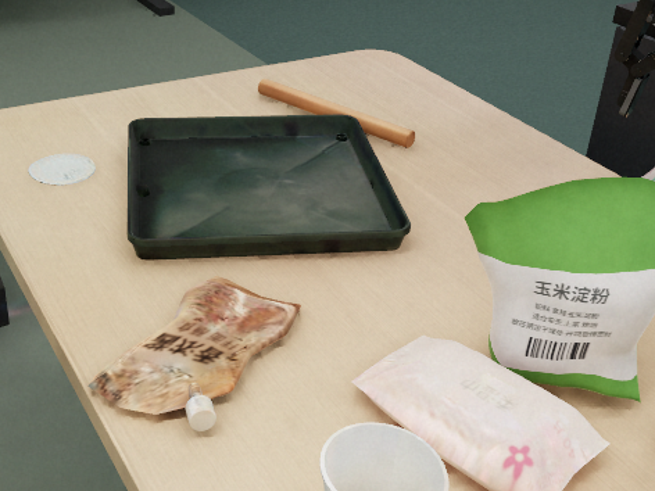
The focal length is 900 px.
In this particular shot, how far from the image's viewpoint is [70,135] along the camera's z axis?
3.629 ft

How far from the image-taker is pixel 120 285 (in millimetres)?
845

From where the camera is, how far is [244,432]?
69.6 cm

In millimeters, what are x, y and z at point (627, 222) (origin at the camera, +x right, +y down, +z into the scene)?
(221, -18, 683)

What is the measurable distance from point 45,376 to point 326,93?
904 mm

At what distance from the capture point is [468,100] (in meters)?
1.283

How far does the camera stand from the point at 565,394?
764 millimetres

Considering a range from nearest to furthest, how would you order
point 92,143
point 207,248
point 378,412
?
point 378,412
point 207,248
point 92,143

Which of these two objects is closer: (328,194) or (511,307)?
(511,307)

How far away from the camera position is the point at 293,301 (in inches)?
33.23

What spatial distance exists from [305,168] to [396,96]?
10.86 inches

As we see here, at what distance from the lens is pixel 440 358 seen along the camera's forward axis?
2.416ft

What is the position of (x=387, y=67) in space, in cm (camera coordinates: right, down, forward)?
(9.1, -27.2, 137.5)

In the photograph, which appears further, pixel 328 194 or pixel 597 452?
pixel 328 194

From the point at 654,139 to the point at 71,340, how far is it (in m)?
0.788

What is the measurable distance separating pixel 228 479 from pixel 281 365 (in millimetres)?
133

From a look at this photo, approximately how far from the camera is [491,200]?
103.8 centimetres
